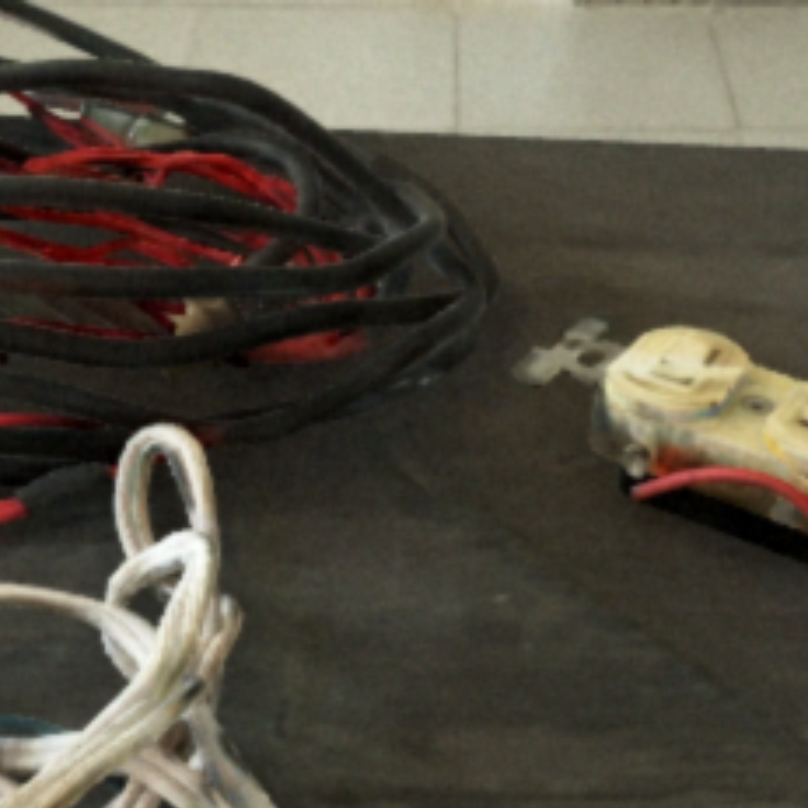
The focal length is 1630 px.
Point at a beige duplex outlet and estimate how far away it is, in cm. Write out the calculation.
Location: (683, 449)
Edges: (715, 531), (776, 372)
Size in the image = sqrt((776 - 715)^2 + (531 - 372)^2) = 170 px
Real size ≈ 4.0 cm
Depth = focal length * real size / size in the image = 1630 * 4.0 / 170 = 38.4 cm
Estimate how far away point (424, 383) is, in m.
0.417
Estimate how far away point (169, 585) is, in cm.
35.0
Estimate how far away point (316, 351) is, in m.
0.410
